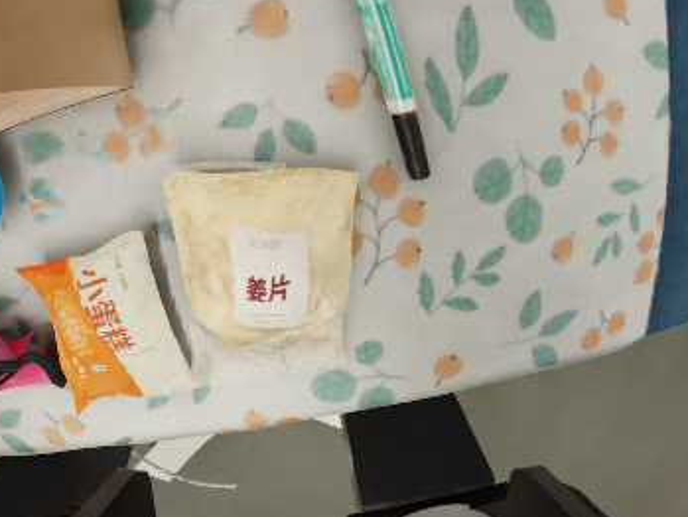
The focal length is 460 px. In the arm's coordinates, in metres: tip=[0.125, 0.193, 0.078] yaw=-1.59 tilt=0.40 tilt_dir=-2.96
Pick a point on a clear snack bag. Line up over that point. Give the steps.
Clear snack bag: pixel (231, 237)
Going straight down, the gripper lands at: (298, 247)
Gap right in the picture ~ -0.037 m
Gap up in the picture ~ 0.006 m
Picture right, in the arm's axes = (cos(yaw), sin(yaw)) = (cos(-1.59), sin(-1.59)) = (-0.019, -1.000)
Picture up, in the arm's axes = (-sin(yaw), cos(yaw)) = (1.000, -0.019)
Move = gap right * picture right + gap up * picture up = -0.037 * (-0.019, -1.000) + 0.006 * (1.000, -0.019) = (0.007, 0.037) m
New position = tip + move = (0.125, 0.193) + (0.007, 0.037) = (0.132, 0.230) m
Distance to move = sqrt(0.007**2 + 0.037**2) = 0.038 m
Lined up already (within 0.02 m)? 0.038 >= 0.02, so no
